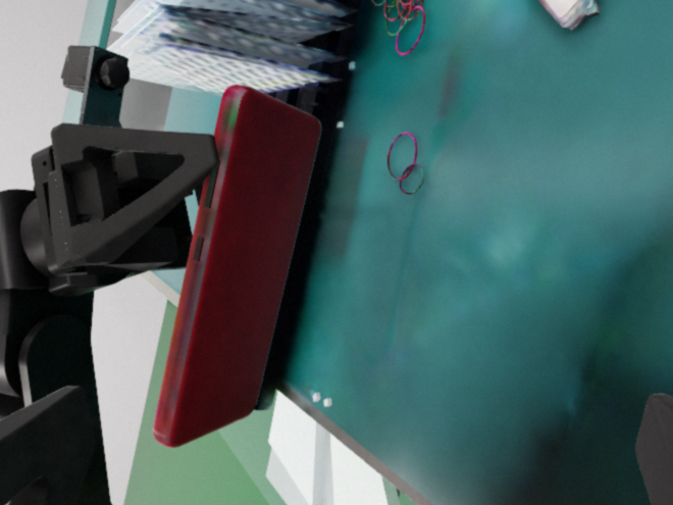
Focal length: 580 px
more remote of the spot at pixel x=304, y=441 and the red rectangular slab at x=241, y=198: The spot at pixel x=304, y=441.
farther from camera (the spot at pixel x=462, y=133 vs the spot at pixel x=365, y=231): The spot at pixel x=365, y=231.
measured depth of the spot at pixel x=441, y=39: 35.2 cm.
